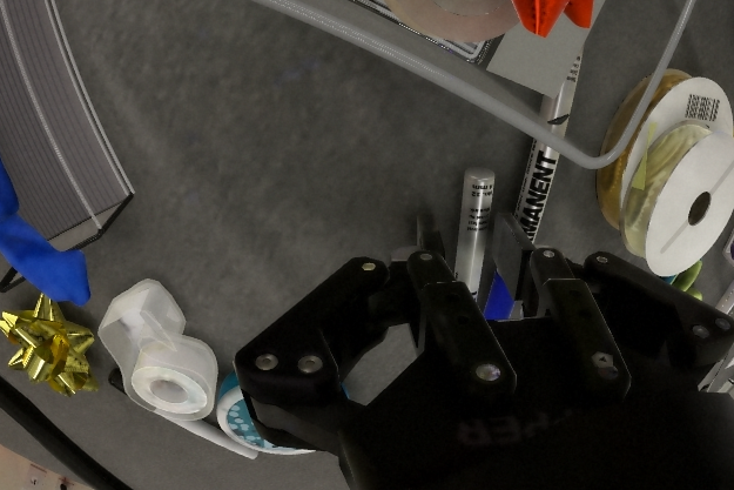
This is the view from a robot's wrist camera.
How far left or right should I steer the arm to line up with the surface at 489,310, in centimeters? 1.7 cm right
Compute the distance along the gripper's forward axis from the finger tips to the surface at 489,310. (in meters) 0.006 m
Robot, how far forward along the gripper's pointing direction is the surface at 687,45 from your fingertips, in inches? 0.9 in
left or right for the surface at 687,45 Right
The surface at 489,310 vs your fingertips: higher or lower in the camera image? Lower
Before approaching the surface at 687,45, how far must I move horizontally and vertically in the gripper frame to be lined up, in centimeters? 12.8 cm right, then 9.6 cm up
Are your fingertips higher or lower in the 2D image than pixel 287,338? Higher
